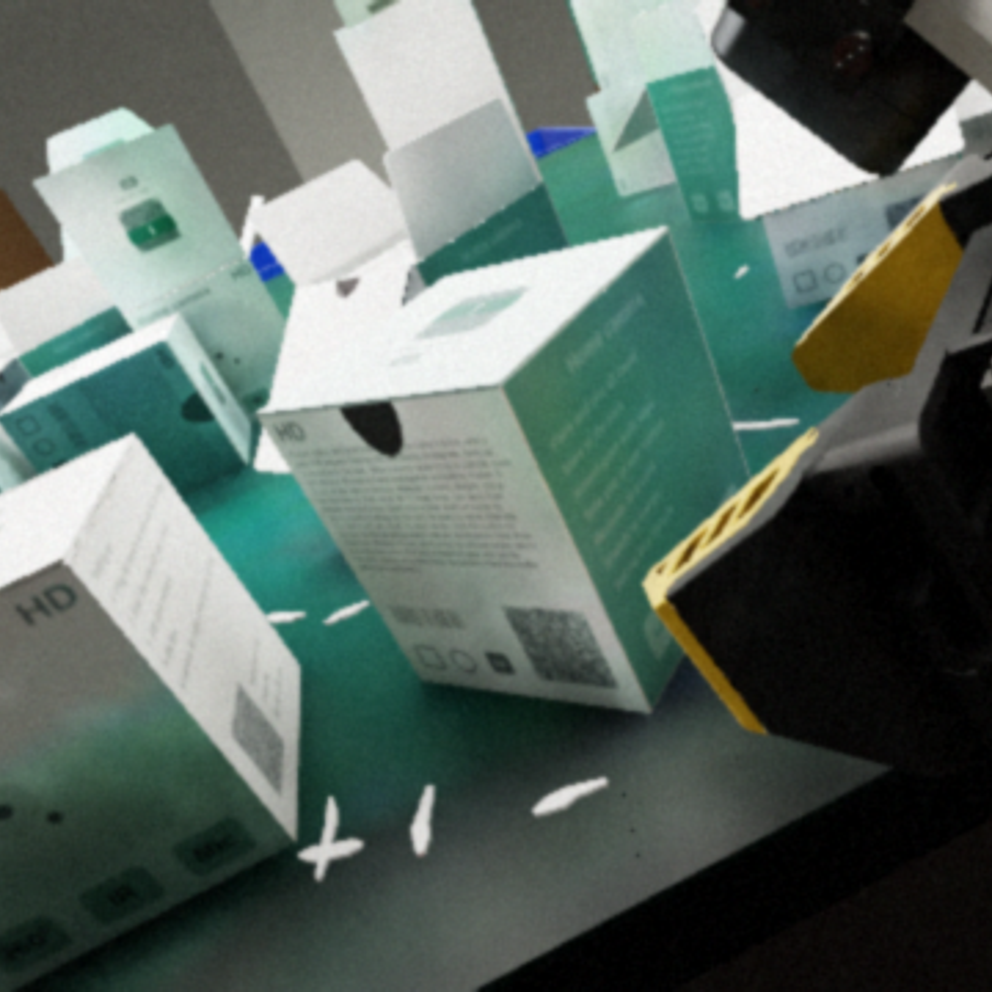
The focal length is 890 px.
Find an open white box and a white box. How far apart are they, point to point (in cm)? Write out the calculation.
Open white box: pixel (103, 166), depth ≈ 53.3 cm
White box: pixel (591, 431), depth ≈ 21.3 cm
Difference across the image ≈ 34.9 cm
Depth difference = 53.3 − 21.3 = 32.0 cm
Distance = √(difference across the image² + depth difference²) = √(34.9² + 32.0²) = 47.3 cm
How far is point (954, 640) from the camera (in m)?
0.138
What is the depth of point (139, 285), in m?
0.564
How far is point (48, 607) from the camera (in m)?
0.198
